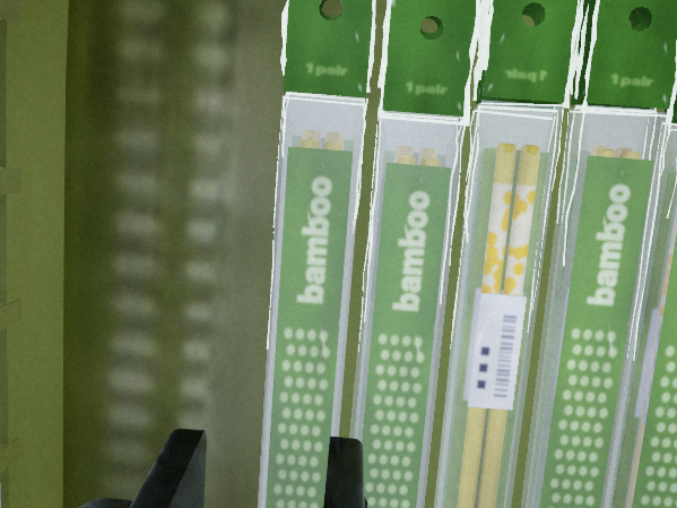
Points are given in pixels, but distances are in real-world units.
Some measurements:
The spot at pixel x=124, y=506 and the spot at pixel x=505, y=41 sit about 16.6 cm from each other.
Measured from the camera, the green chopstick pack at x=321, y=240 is 23.9 cm away.
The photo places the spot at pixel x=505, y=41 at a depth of 23.1 cm.
